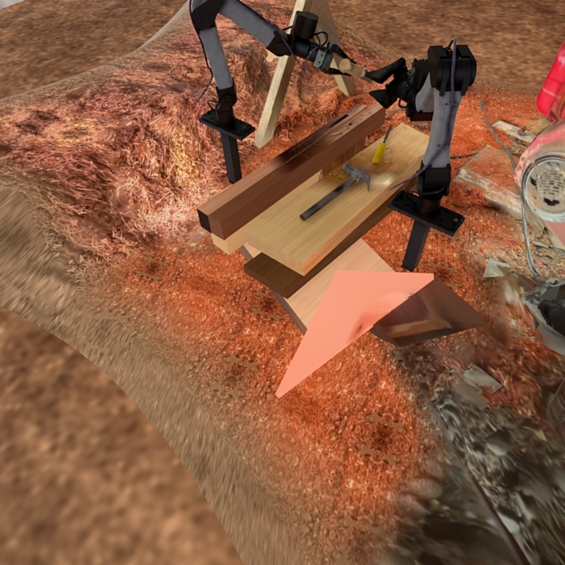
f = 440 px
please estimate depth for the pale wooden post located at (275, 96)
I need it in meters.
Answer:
approx. 1.79 meters
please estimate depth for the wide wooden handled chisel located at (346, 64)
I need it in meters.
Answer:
approx. 1.42 meters
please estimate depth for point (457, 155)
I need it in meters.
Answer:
approx. 1.86 meters
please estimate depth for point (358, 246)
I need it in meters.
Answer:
approx. 1.49 meters
